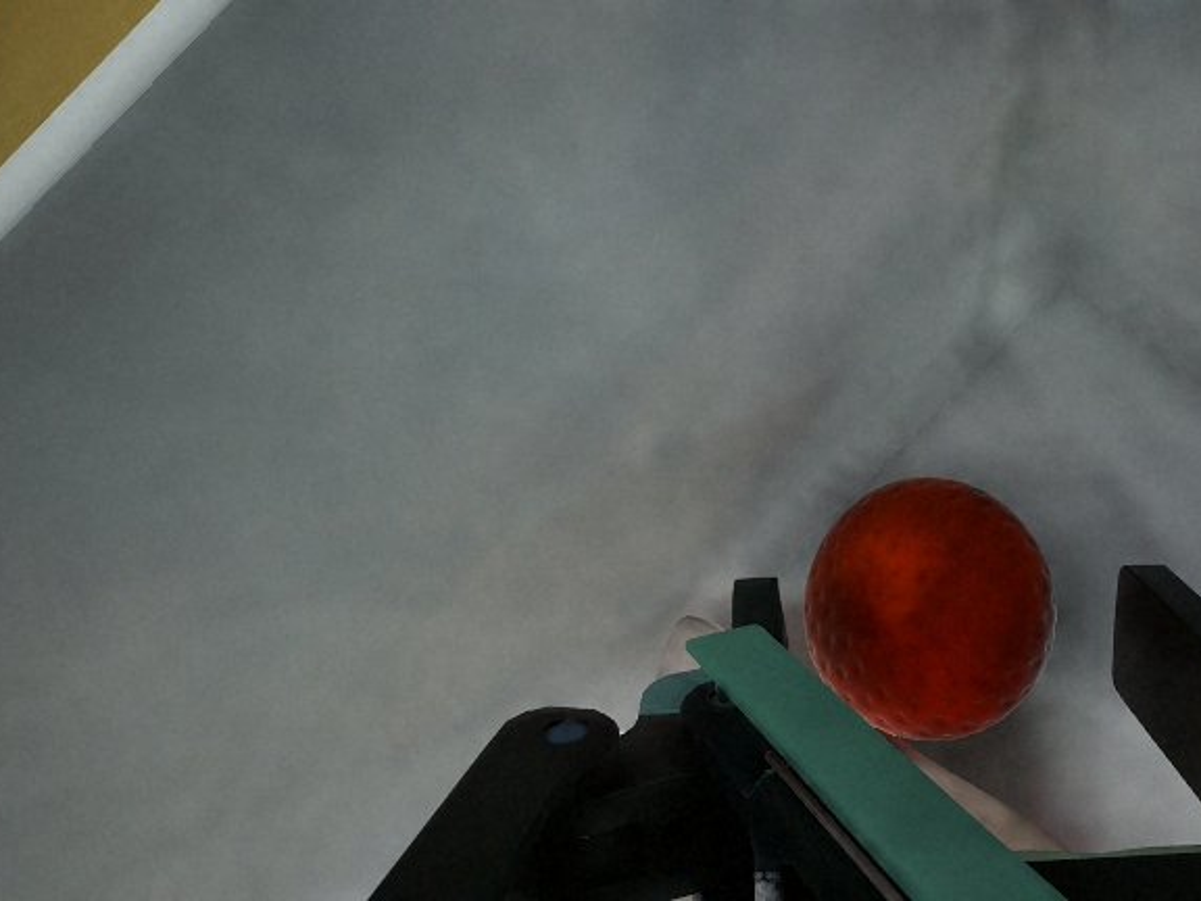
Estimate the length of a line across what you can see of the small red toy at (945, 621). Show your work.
Real span ≈ 4.3 cm
Endpoints: (836, 523), (1027, 695)
Apparent span = √((1027 - 836)² + (695 - 523)²) = 257 px
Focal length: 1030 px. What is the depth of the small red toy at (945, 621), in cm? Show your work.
Depth = focal length × real span / apparent span = 1030 × 4.3 / 257 = 17.2 cm
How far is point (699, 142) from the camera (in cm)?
12.5
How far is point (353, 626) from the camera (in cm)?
14.4
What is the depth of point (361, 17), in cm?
8.9
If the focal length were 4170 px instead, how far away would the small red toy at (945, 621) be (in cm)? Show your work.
Depth = focal length × real span / apparent span = 4170 × 4.3 / 257 = 69.8 cm
